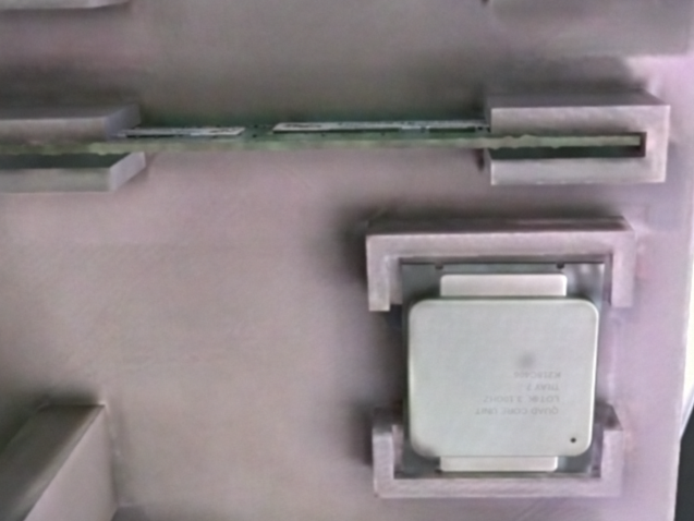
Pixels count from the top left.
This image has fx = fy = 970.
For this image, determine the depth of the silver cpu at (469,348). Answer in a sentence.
The depth is 21.4 centimetres.
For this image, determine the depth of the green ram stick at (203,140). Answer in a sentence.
The depth is 19.6 centimetres.
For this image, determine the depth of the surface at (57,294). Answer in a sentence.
The depth is 23.4 centimetres.
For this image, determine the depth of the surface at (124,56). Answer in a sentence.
The depth is 21.6 centimetres.
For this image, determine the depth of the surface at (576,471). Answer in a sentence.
The depth is 22.6 centimetres.
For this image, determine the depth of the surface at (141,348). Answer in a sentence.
The depth is 23.7 centimetres.
